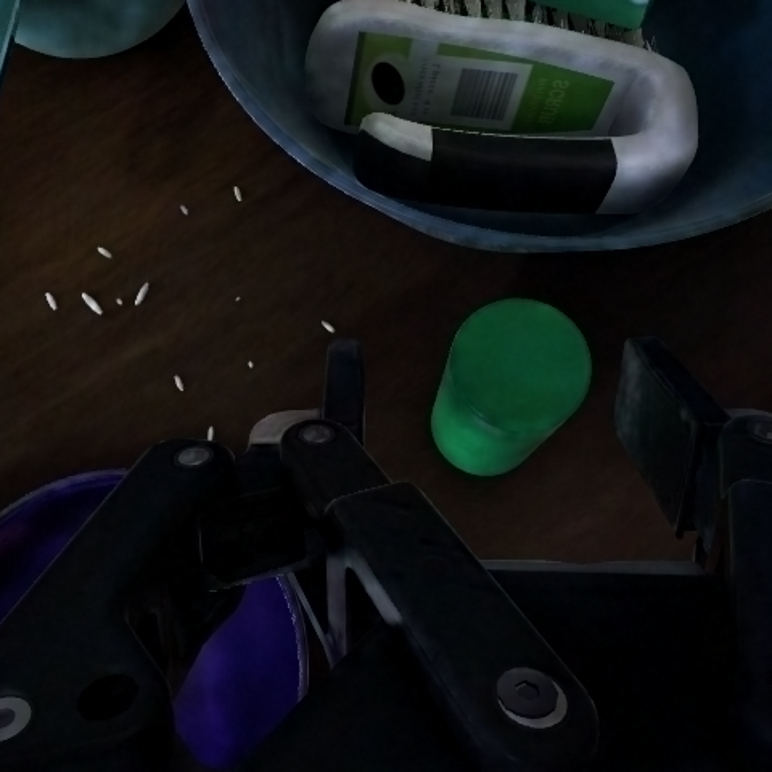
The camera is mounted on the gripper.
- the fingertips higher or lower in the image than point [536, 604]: higher
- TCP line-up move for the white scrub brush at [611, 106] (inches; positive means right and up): +1.7, +1.7
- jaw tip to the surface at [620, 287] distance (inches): 3.2
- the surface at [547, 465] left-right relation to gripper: right
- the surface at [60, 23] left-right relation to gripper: left
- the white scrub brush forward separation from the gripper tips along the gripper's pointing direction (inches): 3.1
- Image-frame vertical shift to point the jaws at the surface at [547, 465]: down
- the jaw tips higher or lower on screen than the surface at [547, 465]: higher
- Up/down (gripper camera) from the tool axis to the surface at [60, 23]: up
